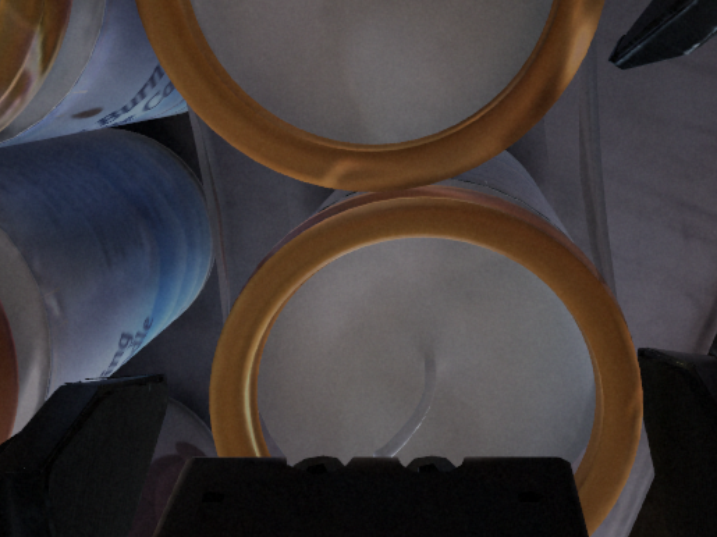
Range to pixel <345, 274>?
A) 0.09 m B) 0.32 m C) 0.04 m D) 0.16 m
D

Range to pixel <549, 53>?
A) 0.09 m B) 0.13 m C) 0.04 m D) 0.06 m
B

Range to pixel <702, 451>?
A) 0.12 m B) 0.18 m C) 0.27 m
A

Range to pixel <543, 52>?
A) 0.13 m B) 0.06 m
A

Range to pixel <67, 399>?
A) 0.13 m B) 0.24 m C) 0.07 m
A

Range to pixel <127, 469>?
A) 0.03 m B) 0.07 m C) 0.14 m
C

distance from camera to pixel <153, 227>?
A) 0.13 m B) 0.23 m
B

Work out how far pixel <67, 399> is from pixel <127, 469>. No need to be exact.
0.02 m

